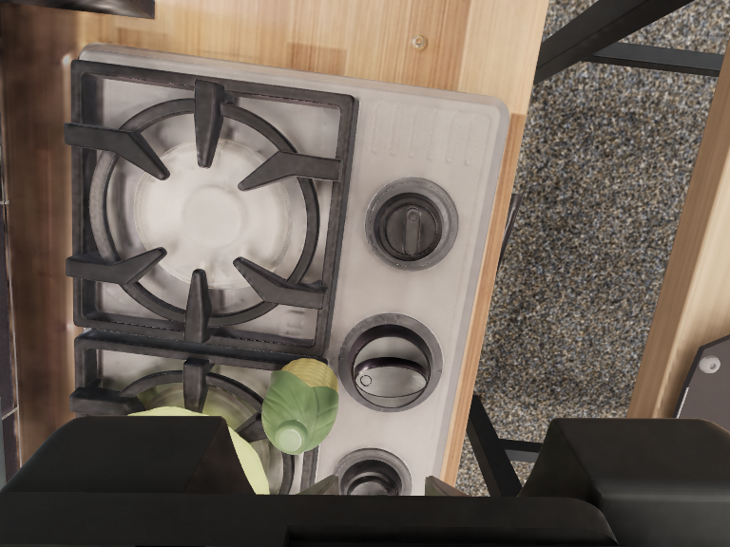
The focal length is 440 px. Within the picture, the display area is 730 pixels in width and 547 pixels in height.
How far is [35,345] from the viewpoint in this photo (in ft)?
0.854

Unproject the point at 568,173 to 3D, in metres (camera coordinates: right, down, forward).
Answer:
(0.349, -0.172, 0.750)

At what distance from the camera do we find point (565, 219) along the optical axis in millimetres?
768

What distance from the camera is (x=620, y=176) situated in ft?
2.461

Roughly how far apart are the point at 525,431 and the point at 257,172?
83.1 centimetres

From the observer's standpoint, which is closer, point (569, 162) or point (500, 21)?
point (500, 21)

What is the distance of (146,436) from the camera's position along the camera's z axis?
0.160 ft

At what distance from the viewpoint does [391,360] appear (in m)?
0.230

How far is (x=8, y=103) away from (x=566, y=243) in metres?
0.773

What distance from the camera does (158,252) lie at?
0.215 metres

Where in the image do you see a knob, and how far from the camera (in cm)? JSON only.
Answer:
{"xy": [391, 358], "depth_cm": 23.2}

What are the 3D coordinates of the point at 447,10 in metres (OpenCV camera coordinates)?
(0.041, -0.131, 0.218)

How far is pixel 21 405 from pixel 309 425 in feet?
0.662

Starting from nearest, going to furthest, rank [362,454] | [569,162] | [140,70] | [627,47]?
[140,70]
[362,454]
[627,47]
[569,162]

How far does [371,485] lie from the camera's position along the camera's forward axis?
9.85 inches

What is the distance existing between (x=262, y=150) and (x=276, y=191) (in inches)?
0.87

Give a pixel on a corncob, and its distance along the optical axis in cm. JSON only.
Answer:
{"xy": [307, 387], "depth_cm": 20.2}

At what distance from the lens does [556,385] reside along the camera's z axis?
0.838 meters

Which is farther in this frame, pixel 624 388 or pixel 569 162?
pixel 624 388
